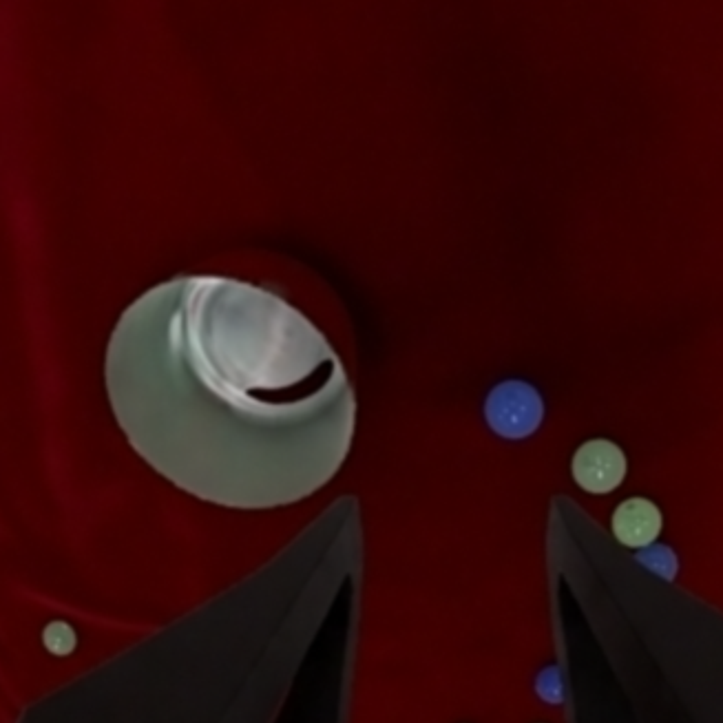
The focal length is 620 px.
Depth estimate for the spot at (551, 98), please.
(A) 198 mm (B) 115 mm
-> B
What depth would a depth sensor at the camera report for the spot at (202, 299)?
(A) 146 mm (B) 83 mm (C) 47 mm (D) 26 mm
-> A
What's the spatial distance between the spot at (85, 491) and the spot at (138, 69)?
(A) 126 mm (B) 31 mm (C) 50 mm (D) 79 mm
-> A
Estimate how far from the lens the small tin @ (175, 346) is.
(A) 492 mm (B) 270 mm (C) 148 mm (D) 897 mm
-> C
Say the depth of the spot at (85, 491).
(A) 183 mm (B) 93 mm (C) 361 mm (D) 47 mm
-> A
